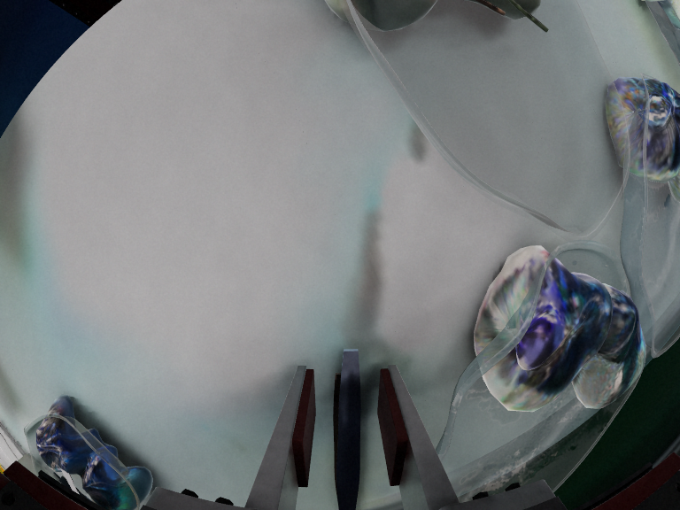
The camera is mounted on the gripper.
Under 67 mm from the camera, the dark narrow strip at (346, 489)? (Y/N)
N

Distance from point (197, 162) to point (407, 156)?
85 mm

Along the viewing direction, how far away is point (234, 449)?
128 mm

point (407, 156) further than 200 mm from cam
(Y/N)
N

